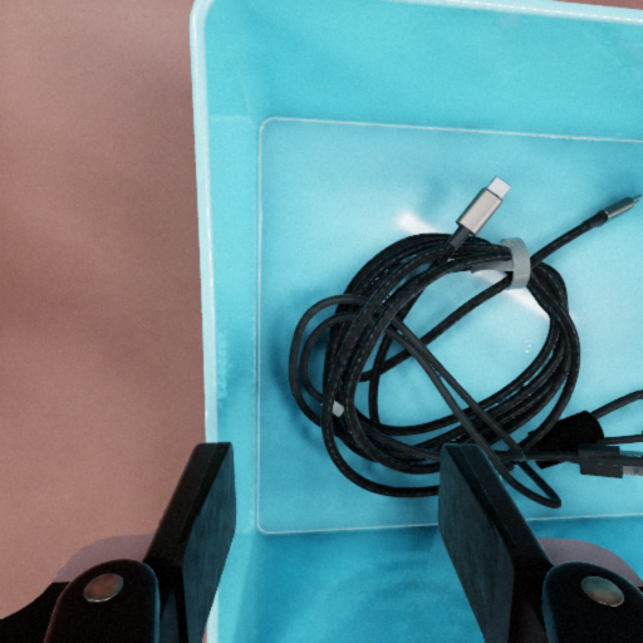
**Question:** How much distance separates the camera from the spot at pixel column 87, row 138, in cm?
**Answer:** The depth is 20.3 centimeters.

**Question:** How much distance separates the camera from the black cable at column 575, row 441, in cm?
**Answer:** The black cable at column 575, row 441 sits about 24.6 centimeters away.

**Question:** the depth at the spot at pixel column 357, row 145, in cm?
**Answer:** 21.4 centimeters.

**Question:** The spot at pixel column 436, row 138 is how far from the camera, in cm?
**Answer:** The camera is 21.8 centimeters from the spot at pixel column 436, row 138.

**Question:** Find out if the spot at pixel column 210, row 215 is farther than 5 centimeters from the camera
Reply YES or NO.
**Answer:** YES

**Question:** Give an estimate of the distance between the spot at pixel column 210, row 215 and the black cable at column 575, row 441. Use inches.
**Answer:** Approximately 9.1 inches.

